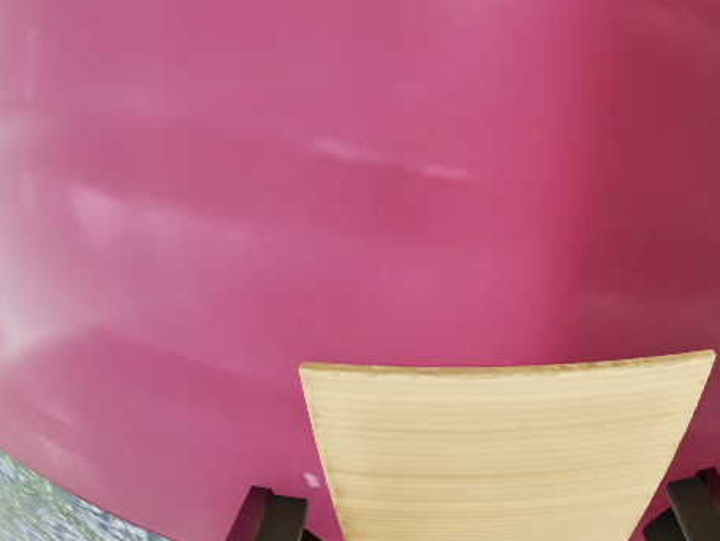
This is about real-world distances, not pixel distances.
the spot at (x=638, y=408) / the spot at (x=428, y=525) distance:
4.7 cm
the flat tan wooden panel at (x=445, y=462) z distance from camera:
7.2 cm
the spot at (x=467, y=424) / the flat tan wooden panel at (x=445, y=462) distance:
1.0 cm
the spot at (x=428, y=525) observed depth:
8.2 cm
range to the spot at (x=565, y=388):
6.1 cm
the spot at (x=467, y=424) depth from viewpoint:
6.7 cm
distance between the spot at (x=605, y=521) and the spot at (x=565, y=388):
4.5 cm
